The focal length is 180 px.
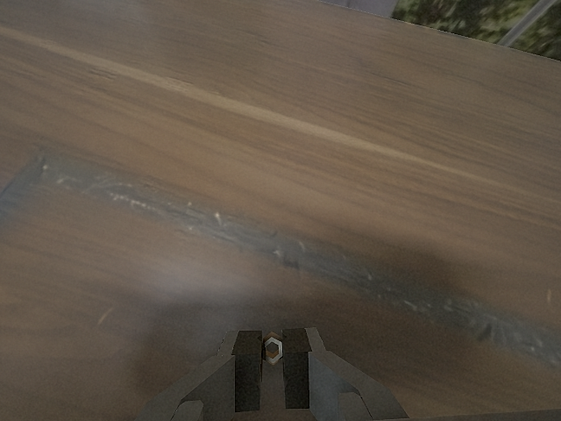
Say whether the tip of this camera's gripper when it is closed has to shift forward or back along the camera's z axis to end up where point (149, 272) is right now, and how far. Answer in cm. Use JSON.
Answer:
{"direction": "forward", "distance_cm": 2.6}

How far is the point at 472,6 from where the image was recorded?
0.17 m

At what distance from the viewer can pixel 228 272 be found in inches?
4.22

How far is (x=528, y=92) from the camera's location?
0.547ft

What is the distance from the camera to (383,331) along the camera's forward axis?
0.10 meters

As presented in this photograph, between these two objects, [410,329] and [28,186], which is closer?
[410,329]

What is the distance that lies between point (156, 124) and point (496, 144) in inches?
10.56

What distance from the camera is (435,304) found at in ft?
0.34

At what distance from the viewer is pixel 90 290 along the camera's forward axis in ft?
0.33

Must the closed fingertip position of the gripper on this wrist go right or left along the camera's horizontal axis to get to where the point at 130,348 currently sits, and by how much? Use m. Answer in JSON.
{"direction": "left", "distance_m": 0.073}

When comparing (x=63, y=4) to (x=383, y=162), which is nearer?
(x=383, y=162)

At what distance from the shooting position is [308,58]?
172 millimetres

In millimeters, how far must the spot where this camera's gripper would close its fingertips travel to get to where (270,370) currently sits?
26

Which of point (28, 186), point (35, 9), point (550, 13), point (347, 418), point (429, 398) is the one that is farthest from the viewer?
point (35, 9)

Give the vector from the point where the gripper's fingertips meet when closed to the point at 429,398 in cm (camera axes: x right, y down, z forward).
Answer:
(7.8, 3.5, 1.1)

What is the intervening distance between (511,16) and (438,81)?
9.5 cm

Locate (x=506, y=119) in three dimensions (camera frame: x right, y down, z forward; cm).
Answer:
(19.1, -7.7, 15.5)

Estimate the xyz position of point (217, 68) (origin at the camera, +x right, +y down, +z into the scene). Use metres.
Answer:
(-0.056, -0.127, 0.164)

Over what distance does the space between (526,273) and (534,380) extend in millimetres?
56

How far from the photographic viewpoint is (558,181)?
136mm

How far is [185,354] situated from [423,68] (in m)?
0.29

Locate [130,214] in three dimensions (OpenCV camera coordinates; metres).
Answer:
(-0.096, 0.003, 0.117)

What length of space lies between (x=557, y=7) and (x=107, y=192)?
1.284ft

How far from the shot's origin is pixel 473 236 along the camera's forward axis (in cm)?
11.9

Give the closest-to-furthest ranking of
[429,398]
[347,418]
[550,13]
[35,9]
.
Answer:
[347,418]
[429,398]
[550,13]
[35,9]

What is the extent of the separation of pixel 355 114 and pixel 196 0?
0.22 meters
